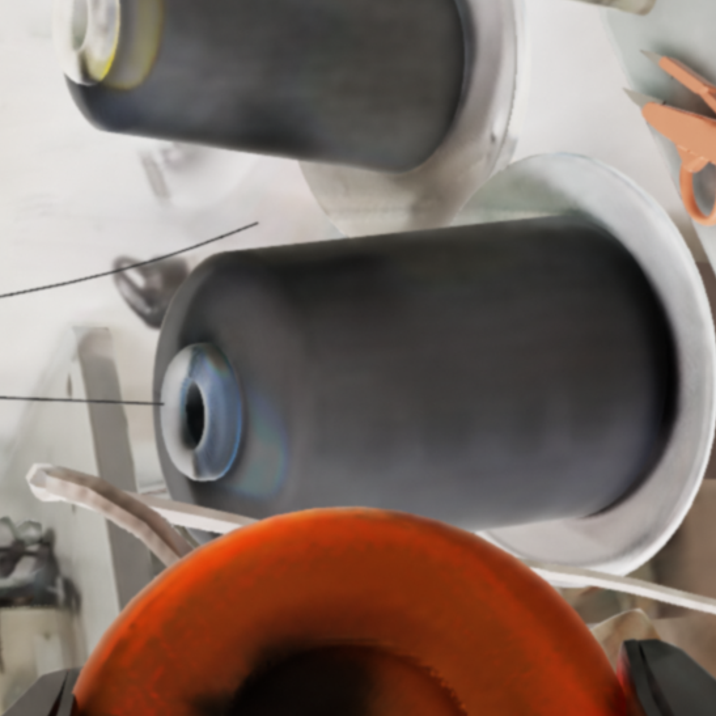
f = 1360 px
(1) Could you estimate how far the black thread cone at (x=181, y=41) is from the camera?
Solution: 0.387 metres
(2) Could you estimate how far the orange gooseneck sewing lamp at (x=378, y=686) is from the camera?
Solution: 0.091 metres
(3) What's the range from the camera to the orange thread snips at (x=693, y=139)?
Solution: 0.600 metres
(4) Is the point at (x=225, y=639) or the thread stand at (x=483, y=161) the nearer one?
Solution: the point at (x=225, y=639)
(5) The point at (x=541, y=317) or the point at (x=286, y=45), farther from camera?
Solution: the point at (x=286, y=45)
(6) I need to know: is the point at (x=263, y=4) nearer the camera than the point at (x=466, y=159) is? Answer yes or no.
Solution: yes
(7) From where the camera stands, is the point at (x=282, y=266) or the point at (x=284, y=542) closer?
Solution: the point at (x=284, y=542)
